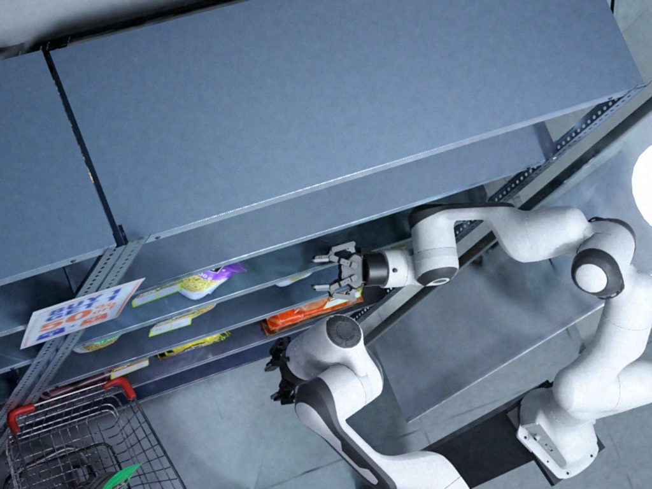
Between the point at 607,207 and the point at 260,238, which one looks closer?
the point at 260,238

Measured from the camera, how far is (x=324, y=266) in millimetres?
3907

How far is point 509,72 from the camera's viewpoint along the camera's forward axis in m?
3.282

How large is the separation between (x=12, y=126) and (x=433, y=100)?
2.644ft

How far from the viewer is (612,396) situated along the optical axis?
12.146ft

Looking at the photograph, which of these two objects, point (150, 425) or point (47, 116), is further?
point (150, 425)

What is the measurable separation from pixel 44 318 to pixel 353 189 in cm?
73.5

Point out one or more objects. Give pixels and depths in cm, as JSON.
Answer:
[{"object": "wire shopping cart", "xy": [79, 473], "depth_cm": 472.0}, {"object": "green snack packet", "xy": [119, 480], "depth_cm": 413.9}]

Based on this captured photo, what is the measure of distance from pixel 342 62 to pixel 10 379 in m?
1.290

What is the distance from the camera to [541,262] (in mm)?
4170

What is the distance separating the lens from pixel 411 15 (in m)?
3.255

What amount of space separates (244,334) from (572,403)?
119.9cm

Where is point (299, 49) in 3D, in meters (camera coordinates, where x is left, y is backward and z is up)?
(0.050, -3.158, 0.365)

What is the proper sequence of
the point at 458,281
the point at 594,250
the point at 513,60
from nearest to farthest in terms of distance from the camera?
the point at 513,60, the point at 594,250, the point at 458,281

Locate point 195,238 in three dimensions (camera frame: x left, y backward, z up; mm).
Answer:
(266, -3417, 12)

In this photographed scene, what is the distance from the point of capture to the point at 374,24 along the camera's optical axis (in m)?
3.224

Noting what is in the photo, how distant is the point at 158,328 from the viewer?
378.5 cm

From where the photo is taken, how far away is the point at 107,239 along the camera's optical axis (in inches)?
114.67
